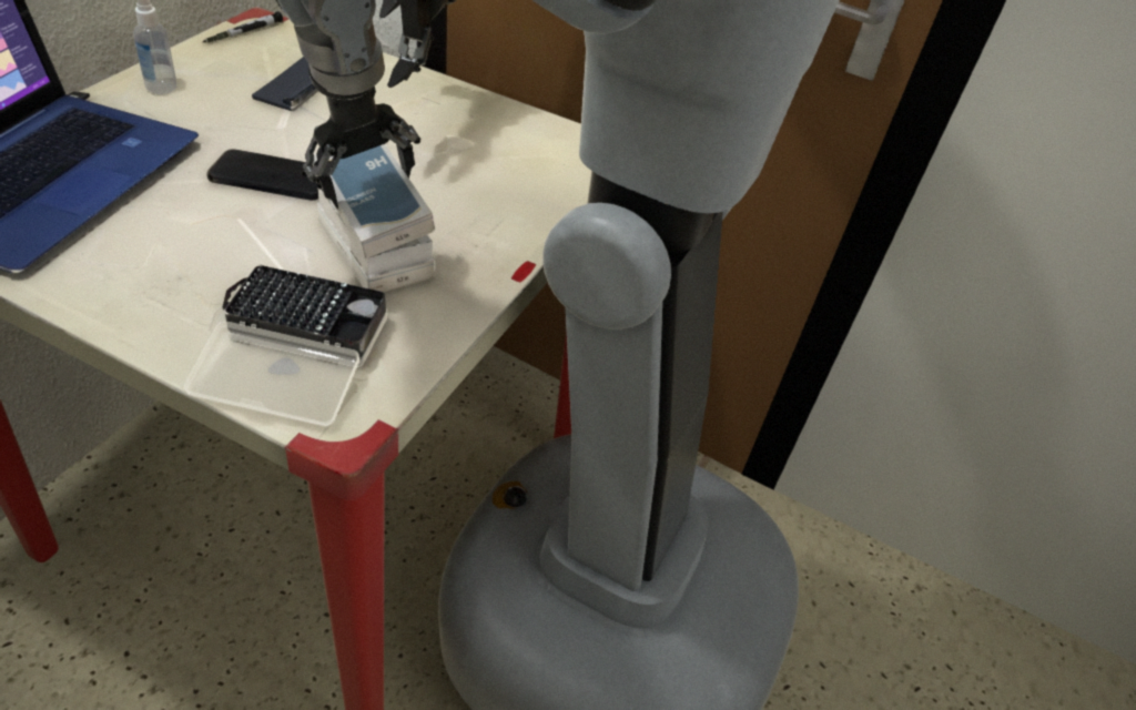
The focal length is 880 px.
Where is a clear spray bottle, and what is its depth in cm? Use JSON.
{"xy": [153, 70], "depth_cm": 131.3}
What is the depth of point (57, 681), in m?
1.45
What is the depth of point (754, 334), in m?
1.72
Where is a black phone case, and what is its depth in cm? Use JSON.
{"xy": [264, 172], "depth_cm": 121.3}
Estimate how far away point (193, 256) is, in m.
1.09
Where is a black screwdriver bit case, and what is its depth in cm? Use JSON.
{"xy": [273, 367], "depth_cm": 96.2}
